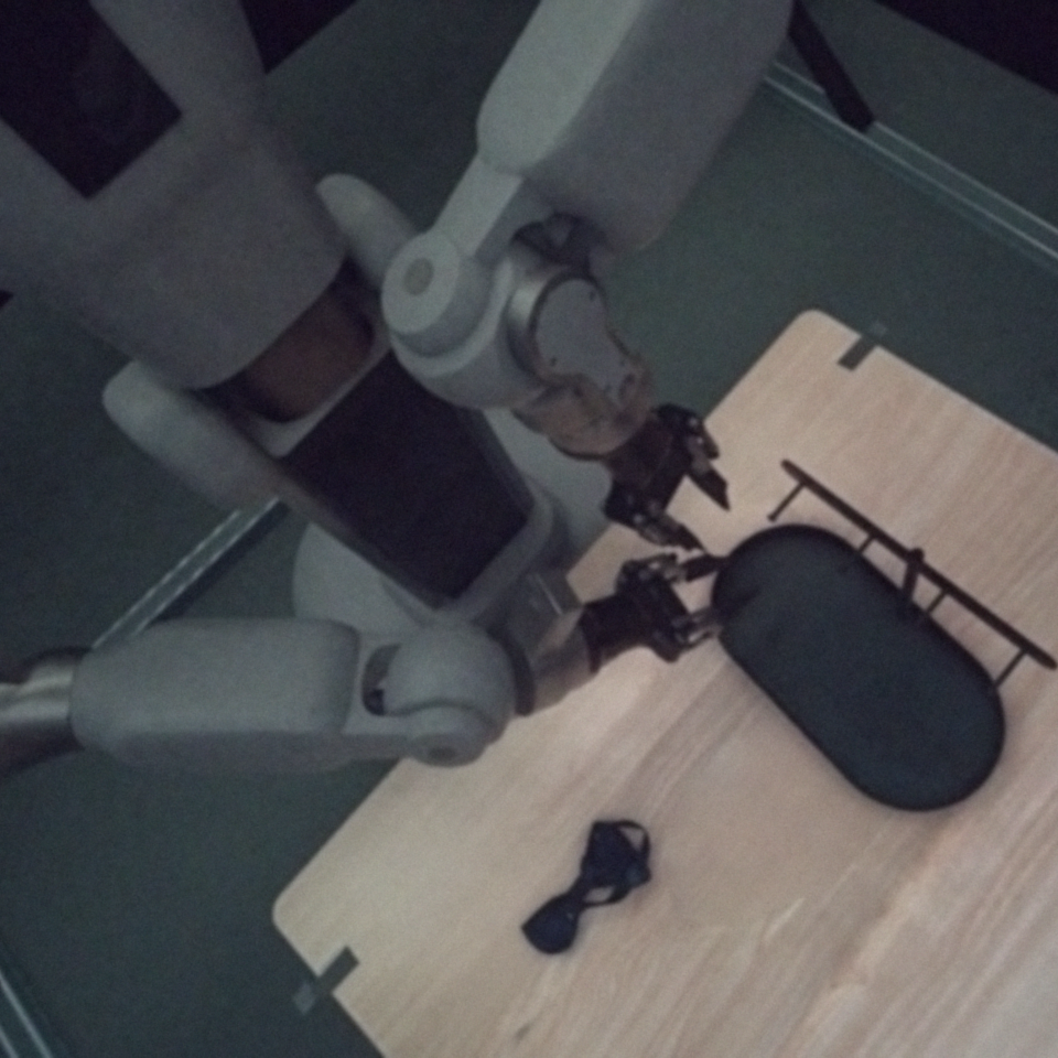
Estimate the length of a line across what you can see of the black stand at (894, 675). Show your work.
Actual size ≈ 30.1 cm
Edges: (737, 545), (998, 761)
Size in pixels = √((998 − 737)² + (761 − 545)²) = 339 px
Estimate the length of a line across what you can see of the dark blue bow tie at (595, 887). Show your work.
Actual size ≈ 13.1 cm
Edges: (549, 954), (640, 824)
Size in pixels = √((640 − 549)² + (954 − 824)²) = 159 px
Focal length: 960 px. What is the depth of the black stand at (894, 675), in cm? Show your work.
Distance from the camera = focal length × actual size / size in pixels = 960 × 30.1 / 339 = 85.2 cm
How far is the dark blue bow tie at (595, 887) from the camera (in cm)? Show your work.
Distance from the camera = focal length × actual size / size in pixels = 960 × 13.1 / 159 = 79.1 cm
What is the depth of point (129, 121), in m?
0.508
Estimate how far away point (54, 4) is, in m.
0.459
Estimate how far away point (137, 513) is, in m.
1.862
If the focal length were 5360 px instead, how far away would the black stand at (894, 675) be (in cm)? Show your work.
Distance from the camera = focal length × actual size / size in pixels = 5360 × 30.1 / 339 = 475.9 cm
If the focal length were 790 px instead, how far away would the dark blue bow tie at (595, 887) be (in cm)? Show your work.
Distance from the camera = focal length × actual size / size in pixels = 790 × 13.1 / 159 = 65.1 cm
